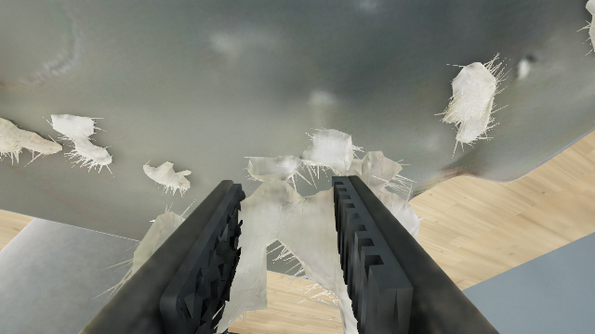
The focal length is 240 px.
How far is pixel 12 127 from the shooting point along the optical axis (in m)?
0.106

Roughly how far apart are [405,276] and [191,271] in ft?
0.093

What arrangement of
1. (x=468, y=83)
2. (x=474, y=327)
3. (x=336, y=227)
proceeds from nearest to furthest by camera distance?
(x=474, y=327), (x=336, y=227), (x=468, y=83)

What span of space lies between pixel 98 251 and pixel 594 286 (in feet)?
6.669

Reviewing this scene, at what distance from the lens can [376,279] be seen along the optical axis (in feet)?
0.098

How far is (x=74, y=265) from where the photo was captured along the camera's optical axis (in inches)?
10.69

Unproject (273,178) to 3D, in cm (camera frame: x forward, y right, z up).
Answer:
(7.0, -0.7, -0.3)

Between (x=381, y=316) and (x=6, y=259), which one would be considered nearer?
(x=381, y=316)

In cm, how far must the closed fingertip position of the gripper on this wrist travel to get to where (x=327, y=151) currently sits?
2.6

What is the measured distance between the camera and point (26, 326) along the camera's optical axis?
0.225 m

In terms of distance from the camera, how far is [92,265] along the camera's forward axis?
0.281 meters

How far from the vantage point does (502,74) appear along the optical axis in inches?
3.54

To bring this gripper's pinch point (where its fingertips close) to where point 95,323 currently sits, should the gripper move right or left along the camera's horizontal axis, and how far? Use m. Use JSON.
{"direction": "left", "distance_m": 0.020}

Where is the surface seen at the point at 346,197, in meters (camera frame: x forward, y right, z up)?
(0.053, 0.011, -0.007)

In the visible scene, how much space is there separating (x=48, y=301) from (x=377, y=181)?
1.140ft

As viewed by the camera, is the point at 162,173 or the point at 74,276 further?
the point at 74,276

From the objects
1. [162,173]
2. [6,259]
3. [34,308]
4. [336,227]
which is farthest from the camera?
[6,259]

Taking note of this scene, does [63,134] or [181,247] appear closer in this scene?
[181,247]

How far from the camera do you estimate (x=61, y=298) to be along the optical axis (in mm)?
250

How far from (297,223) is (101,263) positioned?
13.48 inches

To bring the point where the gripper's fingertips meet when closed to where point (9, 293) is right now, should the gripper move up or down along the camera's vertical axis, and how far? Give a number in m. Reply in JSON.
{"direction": "down", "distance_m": 0.109}

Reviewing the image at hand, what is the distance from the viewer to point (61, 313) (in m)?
0.244

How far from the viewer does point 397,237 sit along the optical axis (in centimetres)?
3.8

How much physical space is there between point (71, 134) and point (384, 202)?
5.11 inches

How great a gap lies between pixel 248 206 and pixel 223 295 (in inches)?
0.85

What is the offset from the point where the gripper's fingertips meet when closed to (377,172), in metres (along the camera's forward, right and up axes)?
(0.004, 0.026, 0.013)

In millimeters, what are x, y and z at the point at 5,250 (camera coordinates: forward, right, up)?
(278, -334, -95)
